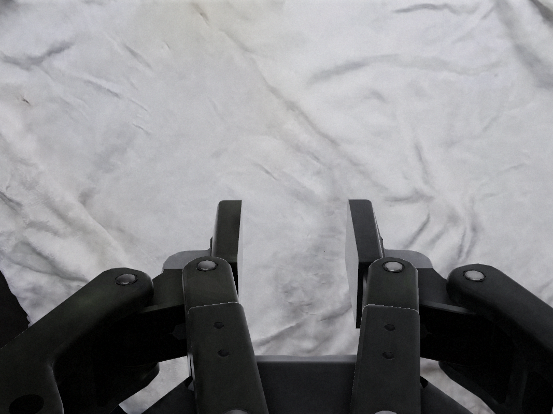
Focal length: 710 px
From the lens, pixel x=226, y=21 is about 34 cm away.
Relative to the camera, pixel x=532, y=149 sits at a depth of 32 cm.
The distance between the lens and pixel x=107, y=24 is 35 cm.
Pixel x=310, y=285 is at a depth of 38 cm.
The distance separating pixel x=196, y=168 and pixel x=107, y=24 is roughly 8 cm.
Of pixel x=455, y=330 and pixel x=196, y=168, the shallower in depth is pixel x=455, y=330.
From where the picture was taken, pixel x=89, y=248 is about 41 cm away.
